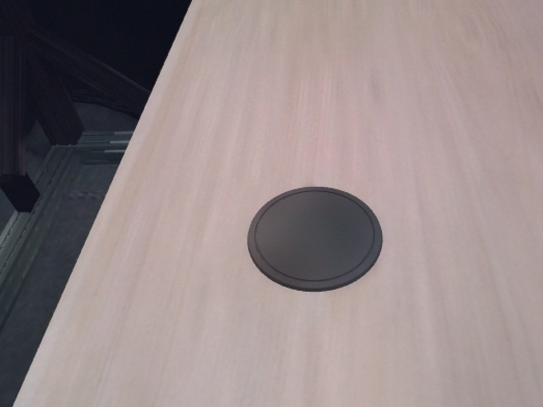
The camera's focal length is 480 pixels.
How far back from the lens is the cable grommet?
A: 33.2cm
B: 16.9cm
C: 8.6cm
B
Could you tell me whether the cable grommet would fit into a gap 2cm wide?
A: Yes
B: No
B
